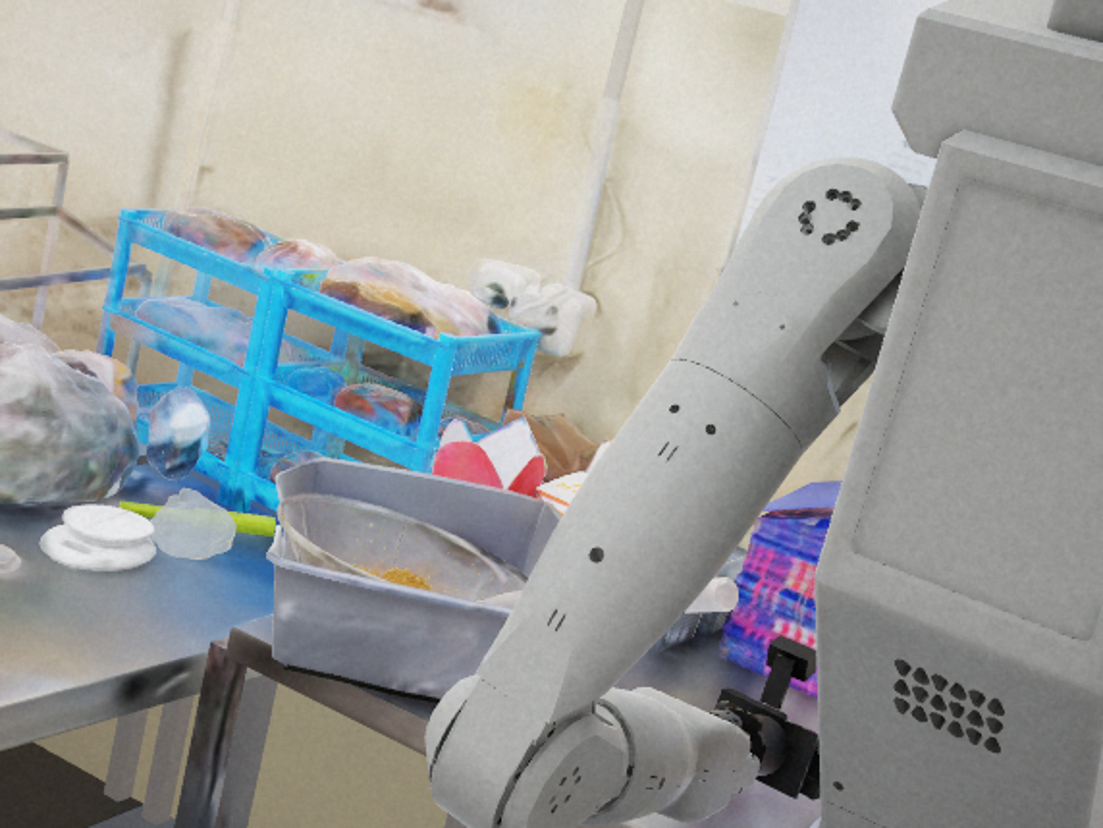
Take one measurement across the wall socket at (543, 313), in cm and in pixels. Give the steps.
True size ≈ 17.9 cm
Edges: (468, 279), (587, 334)
Size in pixels = √((587 − 468)² + (334 − 279)²) = 131 px
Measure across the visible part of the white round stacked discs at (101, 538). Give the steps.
True size ≈ 12.6 cm
Edges: (42, 538), (149, 538)
Size in pixels = 149 − 42 = 107 px
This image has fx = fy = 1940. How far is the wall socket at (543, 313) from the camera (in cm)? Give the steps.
Distance from the camera = focal length × true size / size in pixels = 1940 × 17.9 / 131 = 265.1 cm
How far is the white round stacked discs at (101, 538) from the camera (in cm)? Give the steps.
Distance from the camera = focal length × true size / size in pixels = 1940 × 12.6 / 107 = 228.4 cm
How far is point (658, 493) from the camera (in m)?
1.299
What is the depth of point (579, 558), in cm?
130.1
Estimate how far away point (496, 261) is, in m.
2.551
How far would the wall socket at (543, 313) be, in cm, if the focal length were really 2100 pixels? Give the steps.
Distance from the camera = focal length × true size / size in pixels = 2100 × 17.9 / 131 = 286.9 cm
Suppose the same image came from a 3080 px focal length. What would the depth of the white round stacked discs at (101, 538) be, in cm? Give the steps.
Distance from the camera = focal length × true size / size in pixels = 3080 × 12.6 / 107 = 362.7 cm
